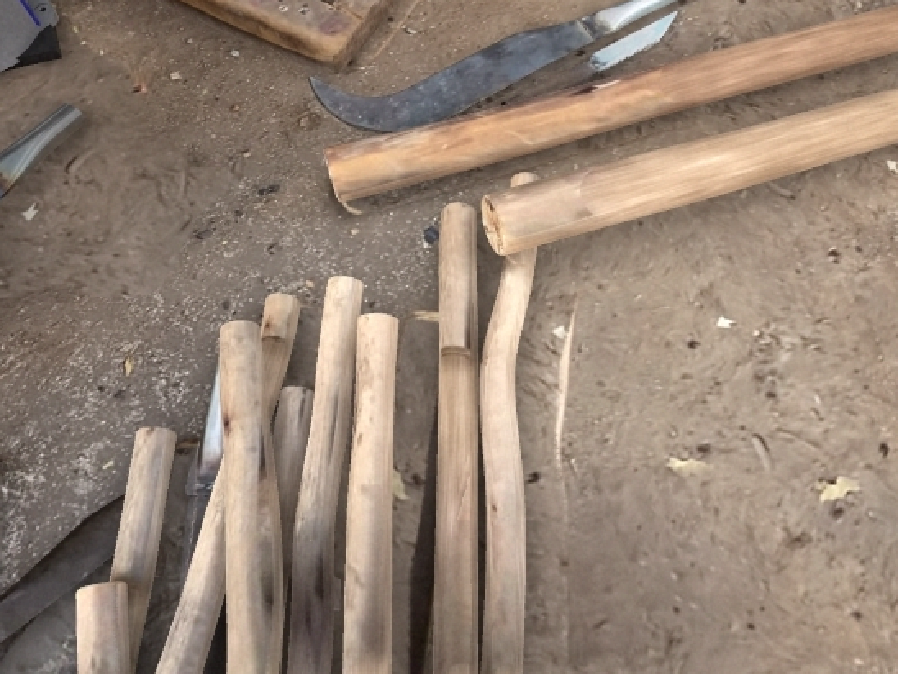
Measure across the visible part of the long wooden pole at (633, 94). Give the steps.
True size ≈ 6.2 cm
Opposite edges: (628, 72), (640, 121)
Size in pixels = √((640 - 628)² + (121 - 72)²) = 50 px
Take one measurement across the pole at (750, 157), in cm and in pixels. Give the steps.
True size ≈ 6.8 cm
Opposite edges: (743, 128), (758, 183)
Size in pixels = √((758 - 743)² + (183 - 128)²) = 57 px
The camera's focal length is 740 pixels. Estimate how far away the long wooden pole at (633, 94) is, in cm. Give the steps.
Depth = focal length · true size / size in pixels = 740 · 6.2 / 50 = 91.8 cm
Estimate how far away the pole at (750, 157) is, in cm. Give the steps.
Depth = focal length · true size / size in pixels = 740 · 6.8 / 57 = 88.3 cm
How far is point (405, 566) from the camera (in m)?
0.750
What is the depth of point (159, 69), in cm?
96.8
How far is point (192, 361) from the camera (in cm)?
81.7
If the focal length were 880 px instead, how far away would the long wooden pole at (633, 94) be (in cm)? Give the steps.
Depth = focal length · true size / size in pixels = 880 · 6.2 / 50 = 109.1 cm
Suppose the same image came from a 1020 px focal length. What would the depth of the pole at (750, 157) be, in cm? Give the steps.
Depth = focal length · true size / size in pixels = 1020 · 6.8 / 57 = 121.7 cm
